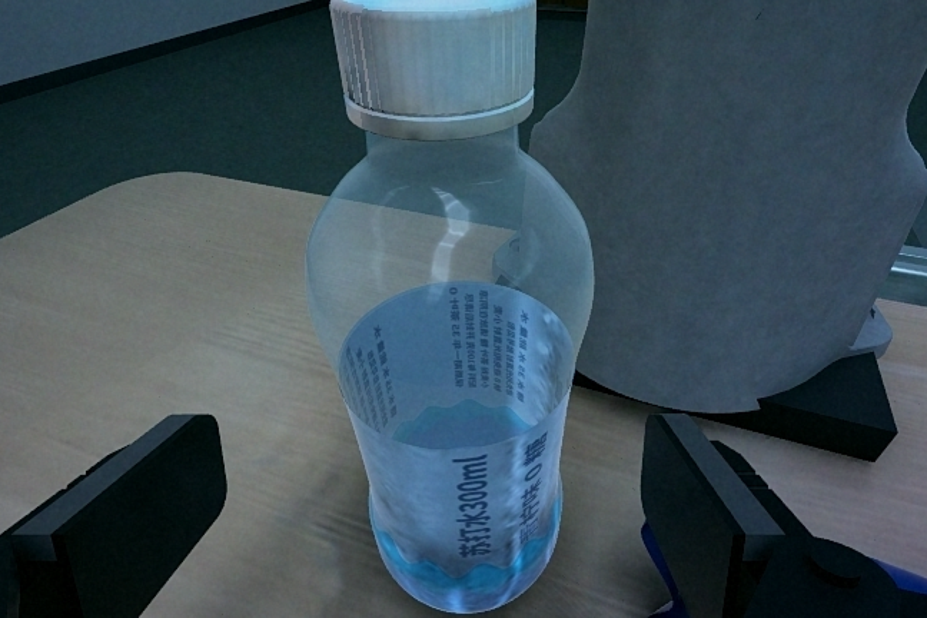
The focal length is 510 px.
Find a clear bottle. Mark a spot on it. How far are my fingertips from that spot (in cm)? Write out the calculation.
Where the fingertips would meet: pixel (435, 441), depth ≈ 11.0 cm
Clear bottle: pixel (485, 272), depth ≈ 8.2 cm
Forward = object depth - fingertip depth = 8.2 - 11.0 = -2.8 cm
Right of the fingertips ≈ 1.1 cm
Down from the fingertips ≈ -3.4 cm
Total distance = √(forward² + right² + down²) = √((-2.8)² + 1.1² + (-3.4)²) = 4.5 cm
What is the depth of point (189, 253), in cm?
32.2
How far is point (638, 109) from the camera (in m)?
0.163
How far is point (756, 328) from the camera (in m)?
0.187
